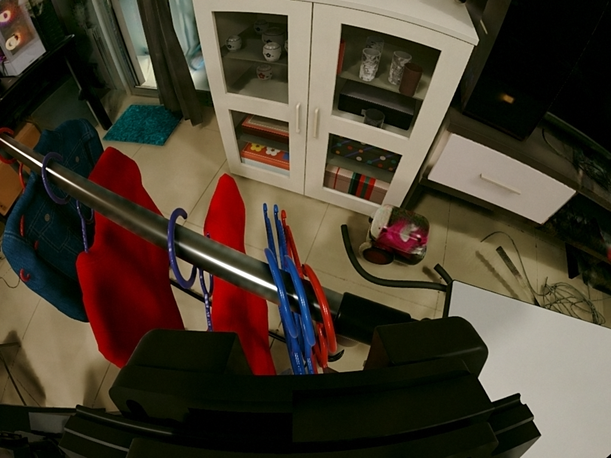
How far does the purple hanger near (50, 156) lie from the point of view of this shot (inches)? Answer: ~9.4 in
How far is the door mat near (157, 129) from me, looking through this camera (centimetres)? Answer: ~158.6 cm
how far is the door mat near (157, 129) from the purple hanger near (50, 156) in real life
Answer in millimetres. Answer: ~1579 mm
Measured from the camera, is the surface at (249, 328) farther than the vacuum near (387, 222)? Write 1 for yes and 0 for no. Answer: 0
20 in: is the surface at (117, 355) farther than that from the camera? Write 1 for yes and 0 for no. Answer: 0
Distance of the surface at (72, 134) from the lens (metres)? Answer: ~0.458 m
